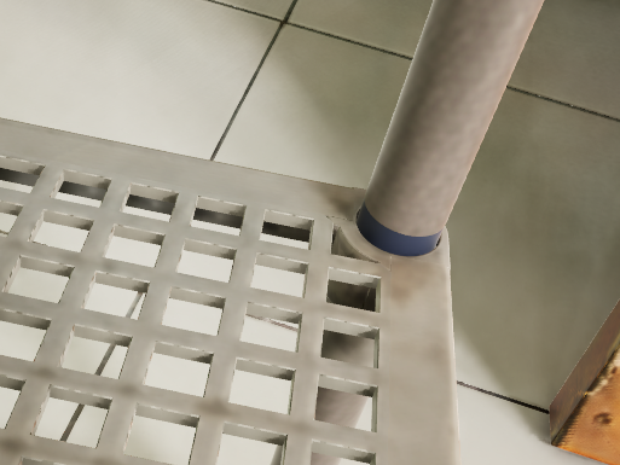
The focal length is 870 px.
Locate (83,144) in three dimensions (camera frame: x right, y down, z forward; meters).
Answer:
(-0.069, -0.027, 0.259)

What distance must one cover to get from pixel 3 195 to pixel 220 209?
0.202 feet

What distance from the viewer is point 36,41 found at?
29.53 inches

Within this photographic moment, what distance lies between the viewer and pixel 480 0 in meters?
0.200

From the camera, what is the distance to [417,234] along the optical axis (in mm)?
245

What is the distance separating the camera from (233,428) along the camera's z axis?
19.6 centimetres

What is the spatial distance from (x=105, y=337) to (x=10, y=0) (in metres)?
0.672

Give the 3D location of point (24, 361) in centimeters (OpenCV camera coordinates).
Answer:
(-6.5, 3.0, 19.6)

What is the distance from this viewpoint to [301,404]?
0.667ft

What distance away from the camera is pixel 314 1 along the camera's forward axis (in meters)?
0.928

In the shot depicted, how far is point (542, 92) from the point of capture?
2.903ft

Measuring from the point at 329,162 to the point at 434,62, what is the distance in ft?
1.644

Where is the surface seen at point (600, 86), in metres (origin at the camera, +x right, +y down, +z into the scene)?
(0.295, -0.150, 0.922)

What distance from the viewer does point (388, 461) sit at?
0.196 meters

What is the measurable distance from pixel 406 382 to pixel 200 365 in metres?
0.330

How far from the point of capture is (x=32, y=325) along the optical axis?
0.209 m
